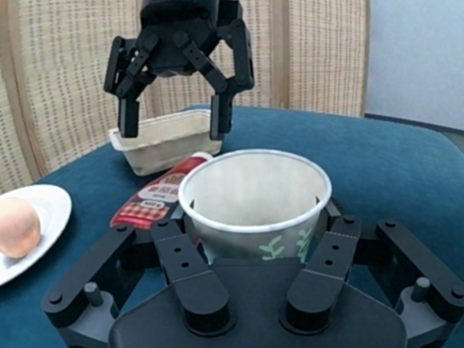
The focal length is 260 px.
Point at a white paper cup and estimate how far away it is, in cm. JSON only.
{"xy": [243, 195], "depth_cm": 16.9}
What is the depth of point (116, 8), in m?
0.677
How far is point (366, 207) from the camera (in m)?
0.269
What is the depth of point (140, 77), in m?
0.220
